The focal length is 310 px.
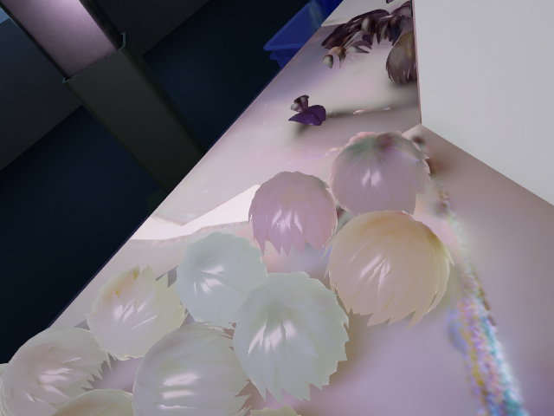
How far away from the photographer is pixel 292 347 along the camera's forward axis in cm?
15.1

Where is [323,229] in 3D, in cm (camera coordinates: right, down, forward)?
(3.1, 1.4, 21.0)

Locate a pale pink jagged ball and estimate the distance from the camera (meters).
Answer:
(377, 170), 0.200 meters

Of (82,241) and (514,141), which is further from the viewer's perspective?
(82,241)

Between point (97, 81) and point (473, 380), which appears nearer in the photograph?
point (473, 380)

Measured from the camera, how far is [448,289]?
19.8cm

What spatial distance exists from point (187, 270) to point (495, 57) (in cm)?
23.0

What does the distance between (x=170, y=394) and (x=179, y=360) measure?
0.051 ft

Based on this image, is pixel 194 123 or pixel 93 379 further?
pixel 194 123

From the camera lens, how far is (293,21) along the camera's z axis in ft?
3.893

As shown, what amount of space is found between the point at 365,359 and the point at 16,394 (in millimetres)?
215

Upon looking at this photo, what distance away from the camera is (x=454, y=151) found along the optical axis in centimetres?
26.5

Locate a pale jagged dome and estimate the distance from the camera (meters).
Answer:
(273,328), 0.154 meters

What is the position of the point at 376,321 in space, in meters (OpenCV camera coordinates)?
(0.054, 0.062, 0.173)

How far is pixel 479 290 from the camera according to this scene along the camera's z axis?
19.2cm

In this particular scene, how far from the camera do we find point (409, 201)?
208 mm

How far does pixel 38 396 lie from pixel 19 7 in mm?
627

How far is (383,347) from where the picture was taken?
0.192m

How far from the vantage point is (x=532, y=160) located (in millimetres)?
203
